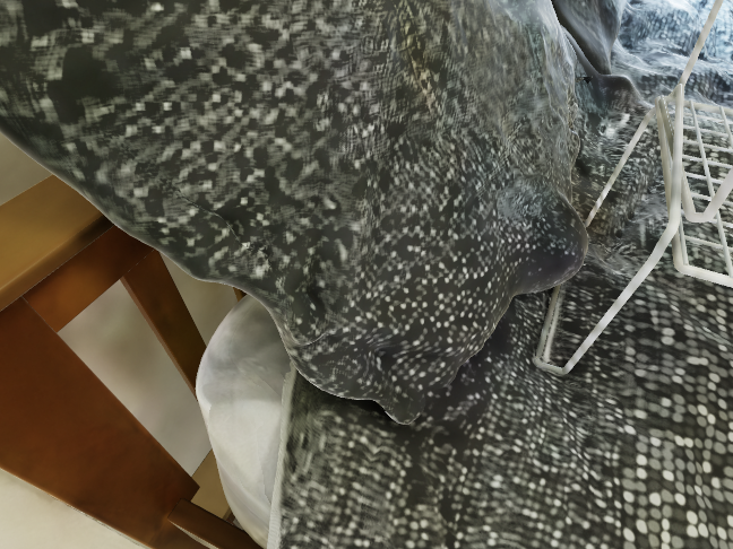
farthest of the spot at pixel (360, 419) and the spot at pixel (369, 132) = the spot at pixel (360, 419)
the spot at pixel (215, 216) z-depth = 0.261 m
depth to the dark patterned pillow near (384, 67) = 0.274 m
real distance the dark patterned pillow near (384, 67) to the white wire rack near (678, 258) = 0.219 m
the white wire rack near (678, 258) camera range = 0.258 m
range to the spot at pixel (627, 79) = 0.659 m
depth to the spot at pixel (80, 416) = 0.349 m
